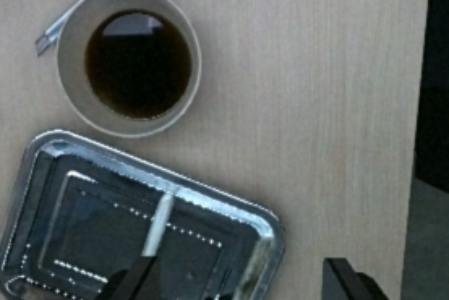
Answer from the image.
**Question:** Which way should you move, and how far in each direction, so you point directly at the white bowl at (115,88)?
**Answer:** Roughly 11.2 cm left and 6.7 cm up.

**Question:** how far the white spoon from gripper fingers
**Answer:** It measures 29.2 cm.

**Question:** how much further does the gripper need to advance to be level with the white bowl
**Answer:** Close to 26.6 cm.

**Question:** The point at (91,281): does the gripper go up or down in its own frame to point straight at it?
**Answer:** Move the gripper down.

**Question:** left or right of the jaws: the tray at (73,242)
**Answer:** Should be left.

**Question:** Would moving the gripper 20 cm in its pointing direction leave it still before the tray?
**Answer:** yes

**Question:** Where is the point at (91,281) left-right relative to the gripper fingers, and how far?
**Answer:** Roughly 15.2 cm left for the point at (91,281).

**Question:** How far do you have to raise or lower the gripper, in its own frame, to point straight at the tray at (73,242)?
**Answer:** Shift 8.5 cm down.

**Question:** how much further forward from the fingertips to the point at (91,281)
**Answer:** Looks like 28.4 cm.

